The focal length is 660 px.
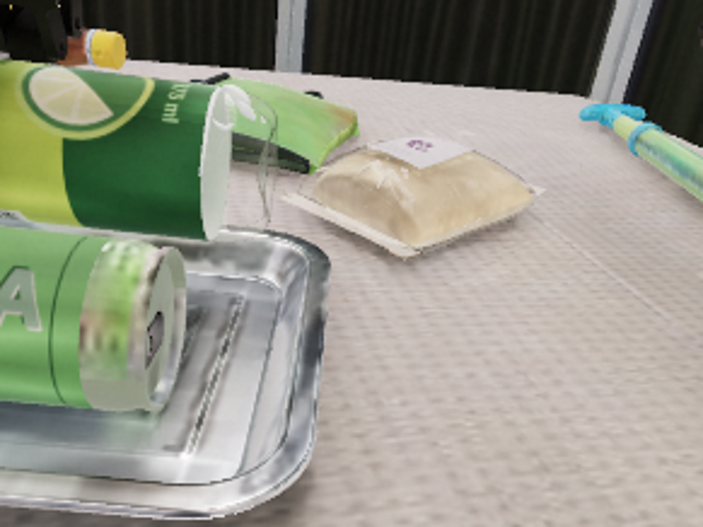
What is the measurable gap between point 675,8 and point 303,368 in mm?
1117

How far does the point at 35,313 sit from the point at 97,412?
4.7 cm

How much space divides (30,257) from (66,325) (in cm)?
2.4

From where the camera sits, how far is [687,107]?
1.150 m

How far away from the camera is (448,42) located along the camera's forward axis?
1.139 meters

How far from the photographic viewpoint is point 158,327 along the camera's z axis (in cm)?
21.2

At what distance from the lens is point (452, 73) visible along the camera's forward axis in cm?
116.0

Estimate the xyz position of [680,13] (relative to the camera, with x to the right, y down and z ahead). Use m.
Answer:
(0.533, -0.399, 1.096)

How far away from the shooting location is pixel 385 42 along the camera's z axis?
3.756 ft

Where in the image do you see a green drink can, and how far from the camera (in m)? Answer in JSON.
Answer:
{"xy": [85, 354], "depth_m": 0.188}

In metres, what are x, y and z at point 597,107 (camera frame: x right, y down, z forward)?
(0.269, -0.166, 0.731)

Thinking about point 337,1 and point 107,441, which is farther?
point 337,1

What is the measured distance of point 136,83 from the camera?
0.244m

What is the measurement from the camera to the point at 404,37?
114.0cm

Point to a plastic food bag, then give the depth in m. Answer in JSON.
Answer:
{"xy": [394, 213], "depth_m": 0.356}

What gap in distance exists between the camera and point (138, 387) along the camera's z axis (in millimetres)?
194

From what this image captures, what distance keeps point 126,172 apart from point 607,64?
1.076 meters
